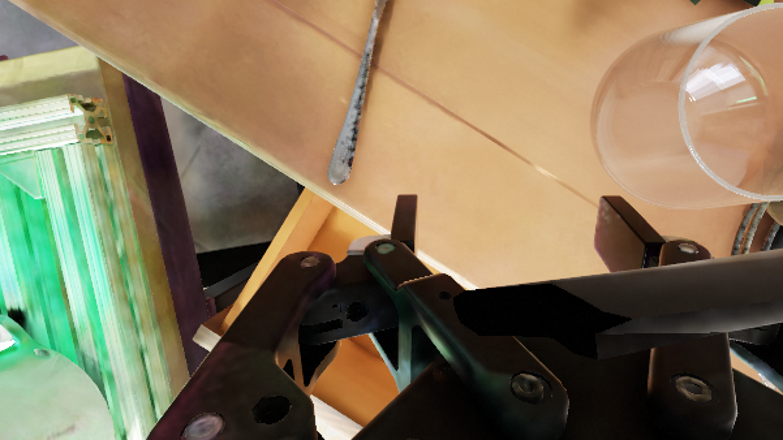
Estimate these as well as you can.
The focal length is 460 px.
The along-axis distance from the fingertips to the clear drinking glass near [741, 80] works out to 91 mm.
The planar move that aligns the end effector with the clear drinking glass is 137 mm right and 38 mm up.
